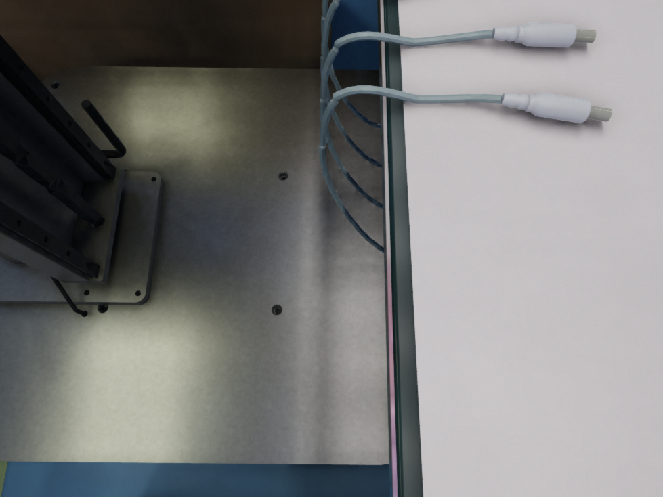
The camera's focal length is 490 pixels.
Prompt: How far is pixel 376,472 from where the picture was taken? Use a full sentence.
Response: Measured from the camera, pixel 376,472 is 33.8 in away.

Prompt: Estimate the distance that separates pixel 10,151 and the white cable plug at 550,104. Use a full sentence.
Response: The direct distance between pixel 10,151 and the white cable plug at 550,104 works out to 15.9 in.

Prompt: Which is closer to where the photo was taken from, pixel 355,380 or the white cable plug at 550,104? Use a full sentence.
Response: Of pixel 355,380 and the white cable plug at 550,104, the shallower in depth is the white cable plug at 550,104.

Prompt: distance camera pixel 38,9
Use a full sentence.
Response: Pixel 38,9 appears at a camera distance of 28.6 in.

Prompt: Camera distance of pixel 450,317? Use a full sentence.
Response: Pixel 450,317 has a depth from the camera of 7.4 in.

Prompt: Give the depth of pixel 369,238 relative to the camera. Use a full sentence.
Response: The camera sees pixel 369,238 at a depth of 14.3 in.

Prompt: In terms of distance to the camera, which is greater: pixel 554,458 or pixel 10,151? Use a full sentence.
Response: Of pixel 554,458 and pixel 10,151, the more distant from the viewpoint is pixel 10,151.

